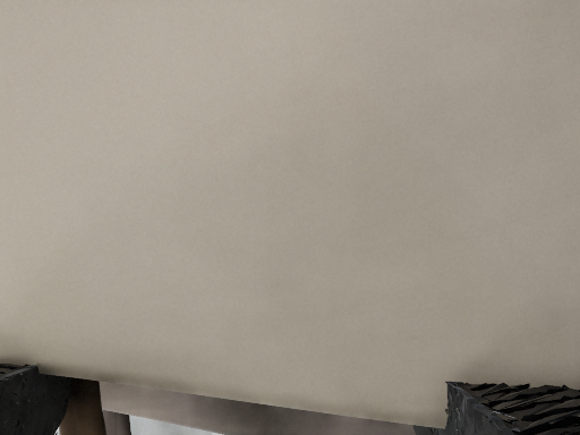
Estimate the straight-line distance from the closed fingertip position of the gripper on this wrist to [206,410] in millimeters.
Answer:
33

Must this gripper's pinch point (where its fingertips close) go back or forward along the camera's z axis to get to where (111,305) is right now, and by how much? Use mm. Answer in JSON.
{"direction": "back", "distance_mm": 23}

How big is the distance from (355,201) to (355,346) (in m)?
0.024

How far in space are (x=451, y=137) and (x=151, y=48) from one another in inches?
2.37

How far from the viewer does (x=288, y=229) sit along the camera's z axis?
0.098 metres

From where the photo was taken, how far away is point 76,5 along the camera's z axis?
116 millimetres

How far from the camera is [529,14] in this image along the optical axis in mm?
102

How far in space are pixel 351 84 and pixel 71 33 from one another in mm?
58

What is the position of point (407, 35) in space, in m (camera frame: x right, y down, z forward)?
(0.022, -0.033, 0.104)

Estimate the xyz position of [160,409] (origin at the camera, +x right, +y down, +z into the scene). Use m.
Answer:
(-0.035, 0.051, 0.151)

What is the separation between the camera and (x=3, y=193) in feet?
0.357

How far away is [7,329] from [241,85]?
6.2cm

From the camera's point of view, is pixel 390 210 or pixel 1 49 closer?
pixel 390 210

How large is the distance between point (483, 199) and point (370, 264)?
0.022m

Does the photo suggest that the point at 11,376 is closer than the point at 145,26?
Yes

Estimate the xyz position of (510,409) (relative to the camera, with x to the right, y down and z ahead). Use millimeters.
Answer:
(30, 26, 77)

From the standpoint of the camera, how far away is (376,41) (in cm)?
10.4

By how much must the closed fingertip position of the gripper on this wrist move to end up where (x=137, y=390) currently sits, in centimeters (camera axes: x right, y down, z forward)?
(-3.1, 1.5, 3.0)

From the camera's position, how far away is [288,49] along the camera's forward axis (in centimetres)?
10.7

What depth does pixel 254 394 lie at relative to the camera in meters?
0.094

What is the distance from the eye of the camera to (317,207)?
0.098 metres

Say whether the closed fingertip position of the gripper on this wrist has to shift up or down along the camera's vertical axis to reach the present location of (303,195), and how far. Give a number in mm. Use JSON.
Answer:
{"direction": "up", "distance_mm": 36}

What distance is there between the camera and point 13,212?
0.353ft

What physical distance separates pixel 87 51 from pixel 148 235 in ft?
0.135

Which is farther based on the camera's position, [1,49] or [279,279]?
[1,49]
